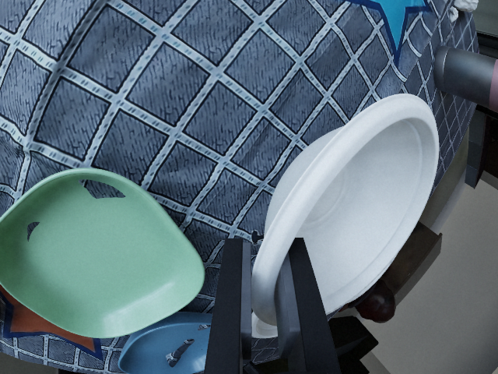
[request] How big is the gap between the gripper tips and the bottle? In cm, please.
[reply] 32.1 centimeters
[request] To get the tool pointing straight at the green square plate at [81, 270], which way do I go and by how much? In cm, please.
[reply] left by 13.5 centimeters, down by 5.4 centimeters
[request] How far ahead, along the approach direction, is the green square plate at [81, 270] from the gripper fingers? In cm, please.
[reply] 2.6 centimeters
